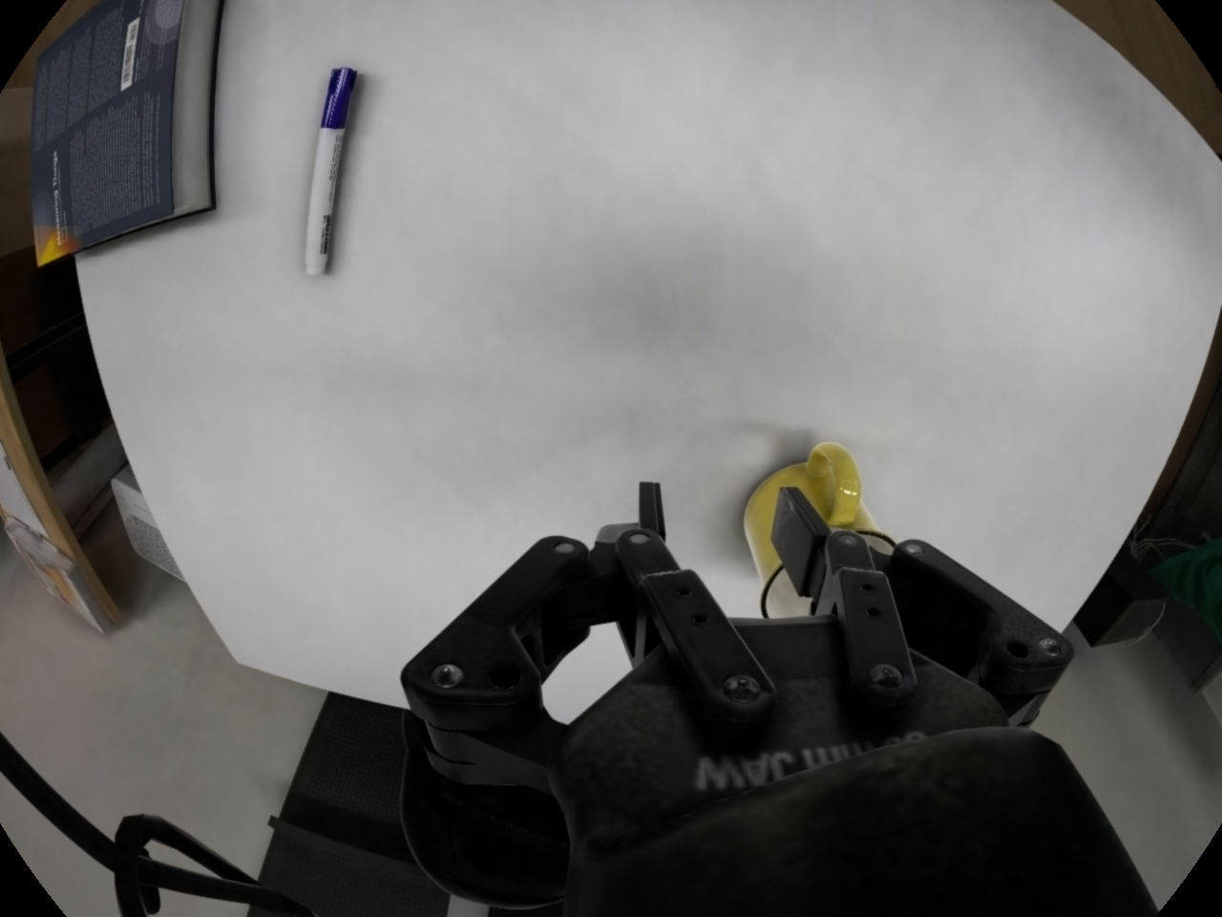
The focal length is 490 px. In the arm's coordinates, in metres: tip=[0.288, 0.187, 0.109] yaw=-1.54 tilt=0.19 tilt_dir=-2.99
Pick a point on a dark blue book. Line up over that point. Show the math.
Dark blue book: pixel (166, 130)
Spot straight below the gripper: (677, 361)
Error right in the picture ≈ -0.318 m
Error up in the picture ≈ 0.188 m
Picture right, in the arm's axes = (cos(yaw), sin(yaw)) = (cos(-1.54), sin(-1.54)) = (0.031, -1.000)
Picture up, in the arm's axes = (-sin(yaw), cos(yaw)) = (1.000, 0.031)
Move = error right × picture right + error up × picture up = -0.318 × (0.031, -1.000) + 0.188 × (1.000, 0.031) = (0.178, 0.324) m
New position = tip + move = (0.288, 0.187) + (0.178, 0.324) = (0.466, 0.511) m
Length of the move = √(0.178² + 0.324²) = 0.370 m
Lined up before moving (within 0.02 m)? 0.370 ≥ 0.02, so no
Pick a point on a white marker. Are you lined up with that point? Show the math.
White marker: pixel (318, 222)
Spot straight below the gripper: (677, 361)
Error right in the picture ≈ -0.218 m
Error up in the picture ≈ 0.100 m
Picture right, in the arm's axes = (cos(yaw), sin(yaw)) = (cos(-1.54), sin(-1.54)) = (0.031, -1.000)
Picture up, in the arm's axes = (-sin(yaw), cos(yaw)) = (1.000, 0.031)
Move = error right × picture right + error up × picture up = -0.218 × (0.031, -1.000) + 0.100 × (1.000, 0.031) = (0.093, 0.221) m
New position = tip + move = (0.288, 0.187) + (0.093, 0.221) = (0.381, 0.408) m
Length of the move = √(0.093² + 0.221²) = 0.240 m
Lined up (within 0.02 m)? 0.240 ≥ 0.02, so no
